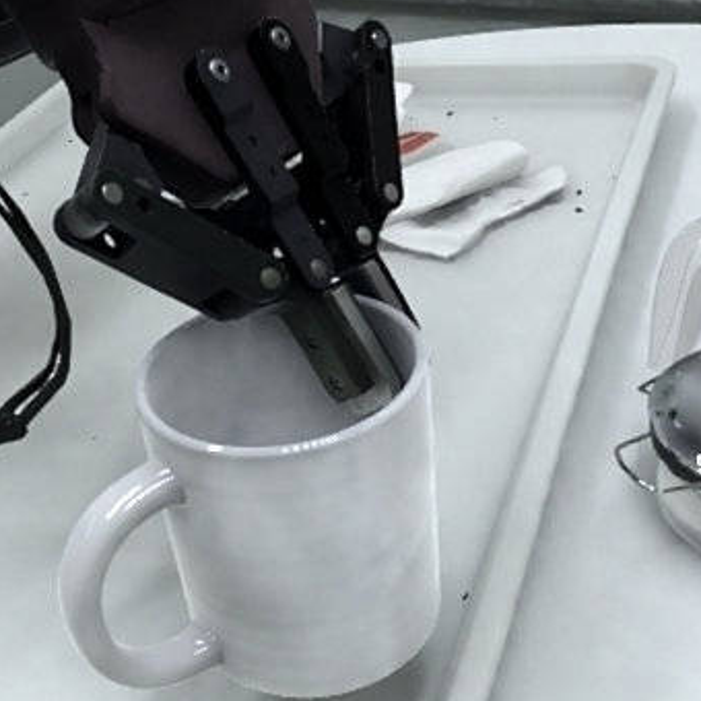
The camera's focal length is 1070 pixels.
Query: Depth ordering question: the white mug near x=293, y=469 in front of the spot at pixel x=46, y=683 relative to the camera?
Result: yes
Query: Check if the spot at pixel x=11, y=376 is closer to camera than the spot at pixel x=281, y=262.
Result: no
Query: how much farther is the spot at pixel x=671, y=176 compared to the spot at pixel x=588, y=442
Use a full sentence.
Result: Measured from the camera, the spot at pixel x=671, y=176 sits behind the spot at pixel x=588, y=442 by 20.1 centimetres.
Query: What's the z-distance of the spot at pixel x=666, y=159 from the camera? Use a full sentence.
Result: The estimated depth of the spot at pixel x=666, y=159 from the camera is 69.2 centimetres.
